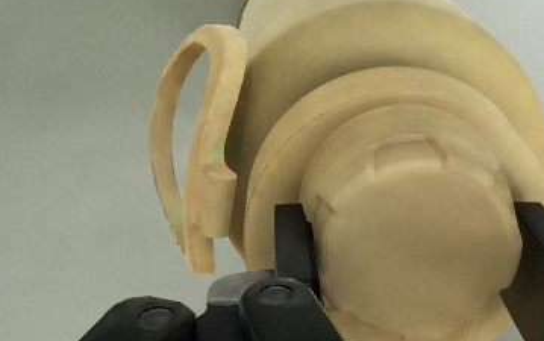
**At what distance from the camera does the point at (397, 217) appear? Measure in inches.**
I'd say 5.8 inches.

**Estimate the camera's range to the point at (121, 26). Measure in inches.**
About 15.7 inches from the camera.

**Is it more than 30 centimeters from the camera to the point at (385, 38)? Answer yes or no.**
no

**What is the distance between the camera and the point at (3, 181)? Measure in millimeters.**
Looks like 428 millimeters.

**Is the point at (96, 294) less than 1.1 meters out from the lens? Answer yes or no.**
yes

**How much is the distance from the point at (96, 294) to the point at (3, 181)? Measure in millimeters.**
~80 millimeters

